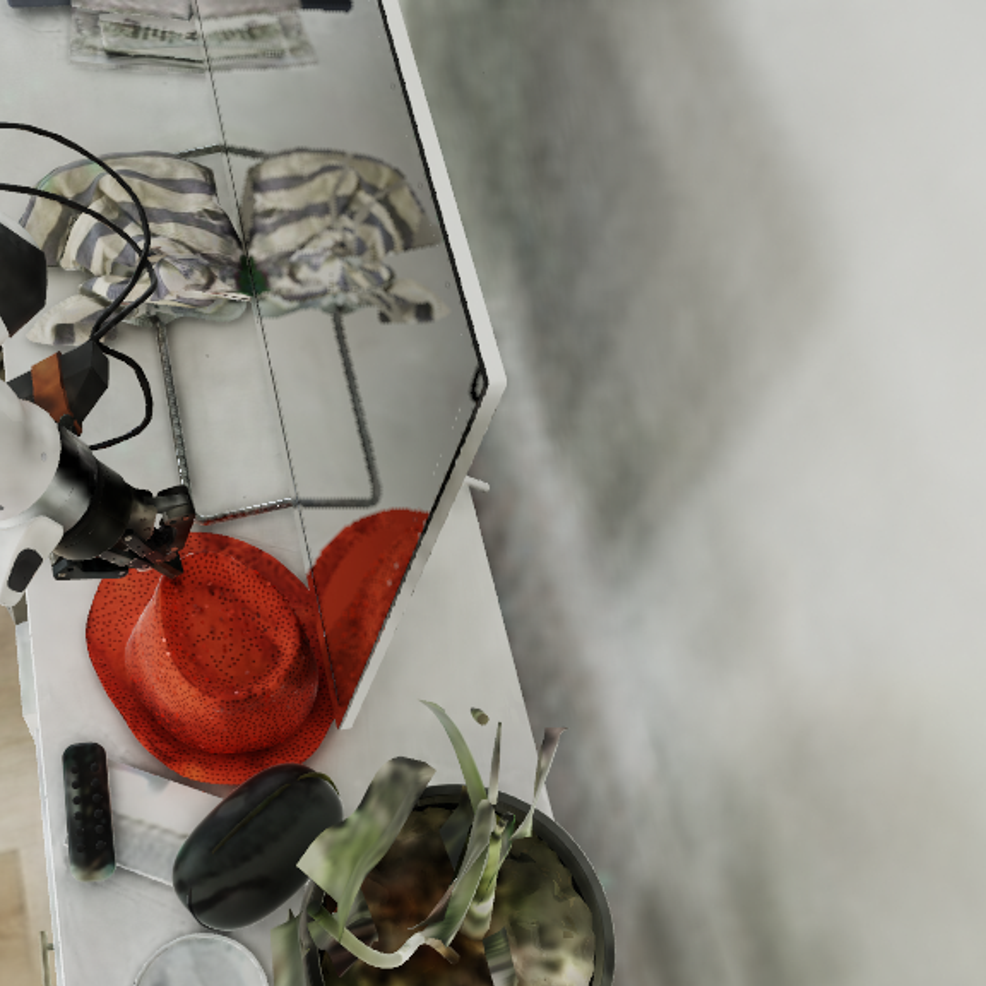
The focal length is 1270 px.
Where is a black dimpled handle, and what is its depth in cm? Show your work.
Position in the image: (83, 779)
Edge pixels: (84, 743), (93, 881)
Apparent size = sqrt((93 - 84)**2 + (881 - 743)**2) = 138 px
True size ~ 12.2 cm
Distance from the camera = focal length * true size / apparent size = 1270 * 12.2 / 138 = 112.3 cm
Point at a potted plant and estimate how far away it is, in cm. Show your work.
Position in the image: (439, 973)
Edge pixels: (302, 896), (605, 896)
Apparent size = 605 - 302 = 303 px
True size ~ 22.2 cm
Distance from the camera = focal length * true size / apparent size = 1270 * 22.2 / 303 = 93.0 cm
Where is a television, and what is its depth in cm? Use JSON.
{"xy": [370, 418], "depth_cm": 90.1}
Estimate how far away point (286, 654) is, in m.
1.128
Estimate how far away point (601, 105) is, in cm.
105.6
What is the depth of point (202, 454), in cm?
129.2
